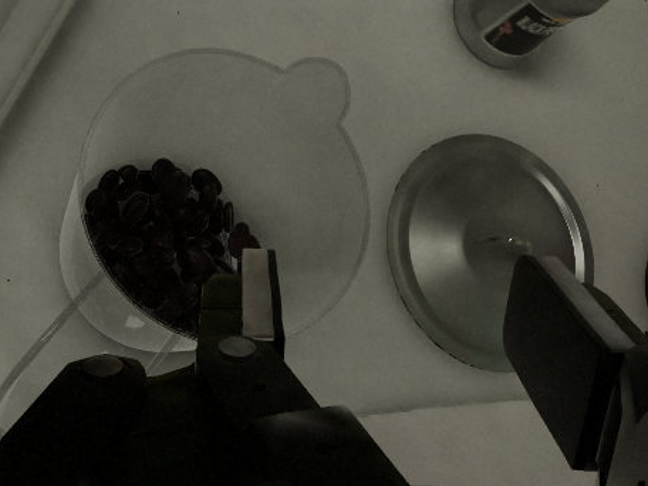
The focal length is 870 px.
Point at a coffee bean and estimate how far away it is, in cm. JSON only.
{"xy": [181, 179], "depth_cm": 29.2}
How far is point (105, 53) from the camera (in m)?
0.314
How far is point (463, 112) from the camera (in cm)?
36.2
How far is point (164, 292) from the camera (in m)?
0.292
